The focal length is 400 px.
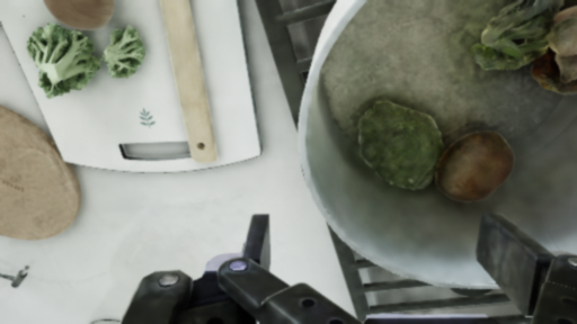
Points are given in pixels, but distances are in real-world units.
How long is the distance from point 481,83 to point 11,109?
43.3 cm

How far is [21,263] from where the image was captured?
52.7 cm

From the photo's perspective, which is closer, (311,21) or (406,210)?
(406,210)

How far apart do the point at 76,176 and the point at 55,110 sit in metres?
0.081

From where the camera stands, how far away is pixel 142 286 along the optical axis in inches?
4.09

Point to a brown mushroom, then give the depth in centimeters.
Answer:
(478, 176), 26.8 centimeters

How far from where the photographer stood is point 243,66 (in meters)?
0.340

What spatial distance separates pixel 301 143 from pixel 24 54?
0.999 ft

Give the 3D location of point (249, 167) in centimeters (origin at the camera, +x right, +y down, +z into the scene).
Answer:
(-4.0, 0.5, 40.5)

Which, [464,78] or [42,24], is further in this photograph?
[42,24]

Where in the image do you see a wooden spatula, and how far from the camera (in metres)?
(174, 26), 0.322 metres

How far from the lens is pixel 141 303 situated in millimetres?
97

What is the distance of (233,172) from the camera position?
41.1cm

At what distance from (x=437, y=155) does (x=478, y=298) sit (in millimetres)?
210

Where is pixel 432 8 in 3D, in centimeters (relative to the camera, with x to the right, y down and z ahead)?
(8.8, -9.4, 24.2)

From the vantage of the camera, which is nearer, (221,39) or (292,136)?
(221,39)

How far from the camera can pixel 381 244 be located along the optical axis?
0.820ft

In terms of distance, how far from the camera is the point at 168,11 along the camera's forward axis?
31.6 cm

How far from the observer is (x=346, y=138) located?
303 millimetres
